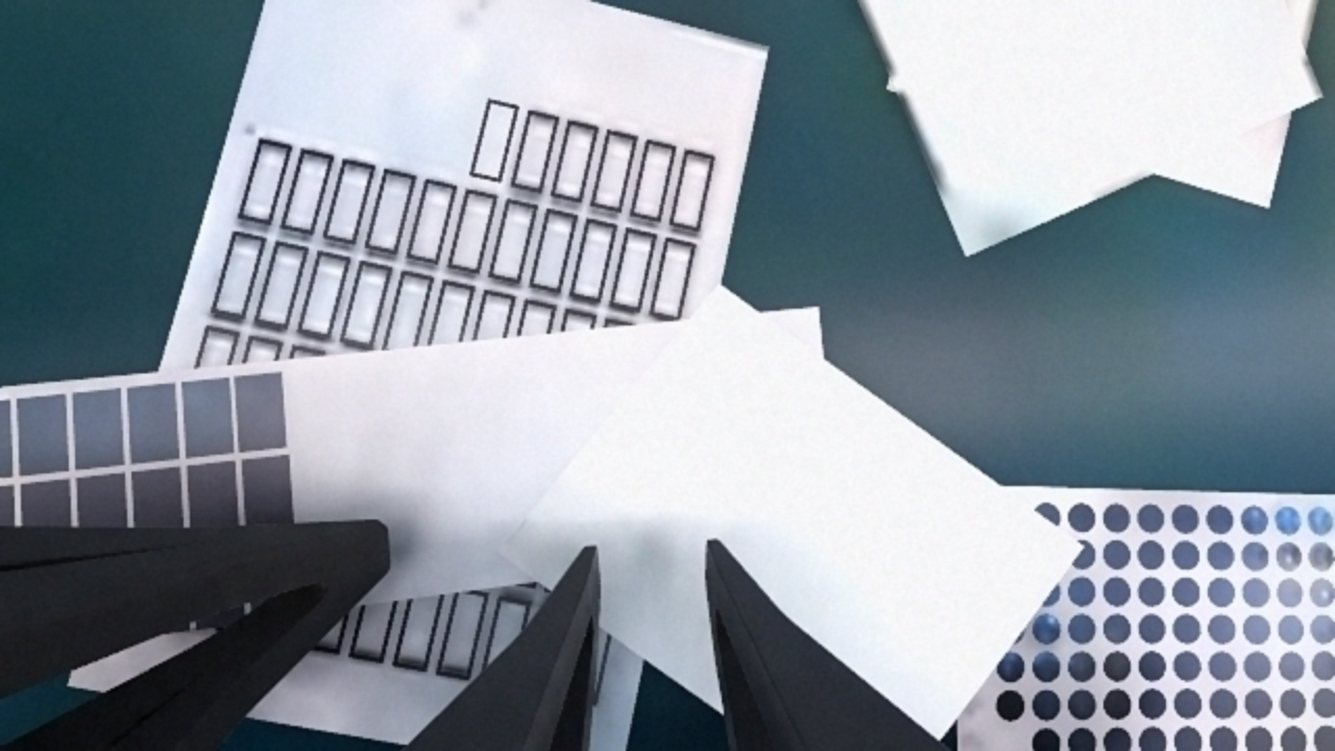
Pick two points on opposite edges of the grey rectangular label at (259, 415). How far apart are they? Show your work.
Actual size ≈ 2.4 cm
Edge pixels: (257, 373), (262, 450)
Size in the image = √((262 - 257)² + (450 - 373)²) = 77 px
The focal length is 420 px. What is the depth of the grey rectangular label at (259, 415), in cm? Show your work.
Distance from the camera = focal length × actual size / size in the image = 420 × 2.4 / 77 = 13.1 cm
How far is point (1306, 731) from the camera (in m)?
0.143
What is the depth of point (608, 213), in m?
0.141
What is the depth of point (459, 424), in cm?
13.4
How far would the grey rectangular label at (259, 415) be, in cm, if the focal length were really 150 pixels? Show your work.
Distance from the camera = focal length × actual size / size in the image = 150 × 2.4 / 77 = 4.7 cm
